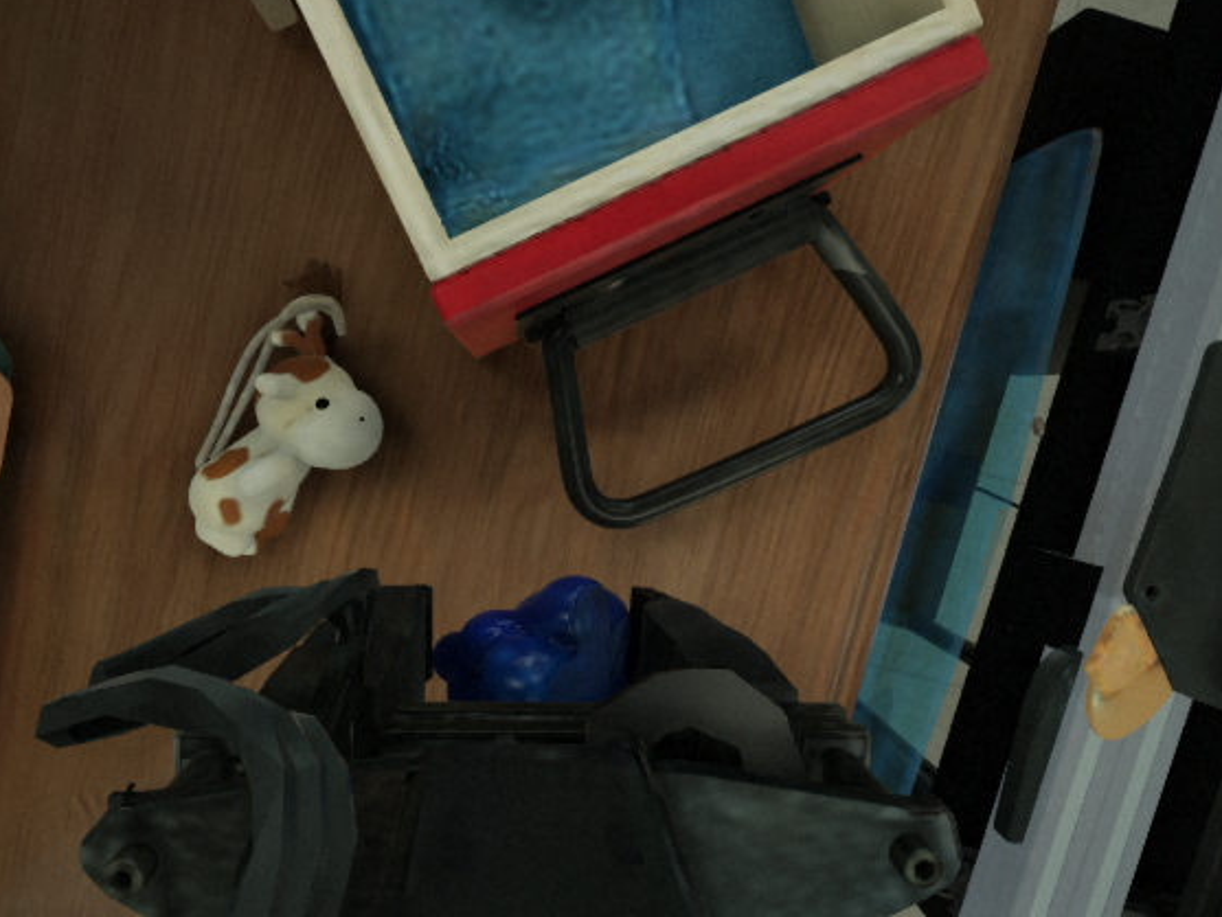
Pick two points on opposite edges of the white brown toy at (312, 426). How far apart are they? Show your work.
True span ≈ 4.3 cm
Opposite edges: (228, 384), (370, 455)
Span in pixels = √((370 - 228)² + (455 - 384)²) = 159 px
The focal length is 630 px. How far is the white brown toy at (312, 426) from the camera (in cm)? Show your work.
Depth = focal length · true span / span in pixels = 630 · 4.3 / 159 = 17.0 cm
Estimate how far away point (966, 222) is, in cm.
20.4
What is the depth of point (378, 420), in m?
0.18
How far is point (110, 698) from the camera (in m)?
0.03
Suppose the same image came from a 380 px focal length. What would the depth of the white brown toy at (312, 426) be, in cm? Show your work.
Depth = focal length · true span / span in pixels = 380 · 4.3 / 159 = 10.3 cm
